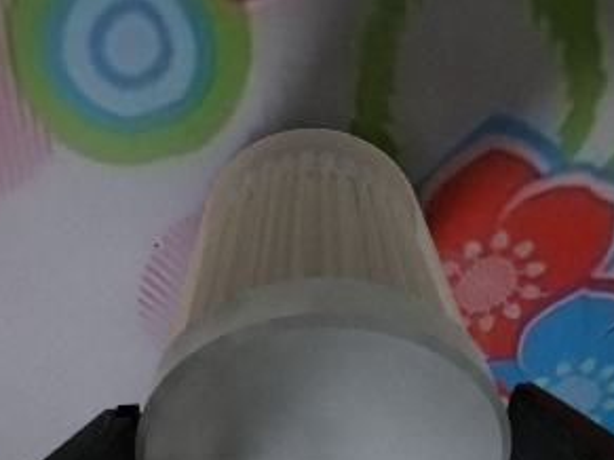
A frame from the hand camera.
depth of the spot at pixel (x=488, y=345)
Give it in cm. Around 17.1 cm.
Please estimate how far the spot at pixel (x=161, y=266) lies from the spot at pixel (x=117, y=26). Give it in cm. Roughly 5.9 cm in a straight line.
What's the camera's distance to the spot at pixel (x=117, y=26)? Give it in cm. The camera is 12.9 cm from the spot at pixel (x=117, y=26).
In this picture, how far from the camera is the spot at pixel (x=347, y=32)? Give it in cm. It's 13.1 cm away.
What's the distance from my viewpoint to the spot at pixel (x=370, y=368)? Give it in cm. I'd estimate 8.1 cm.
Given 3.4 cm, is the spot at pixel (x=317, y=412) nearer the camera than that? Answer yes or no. No
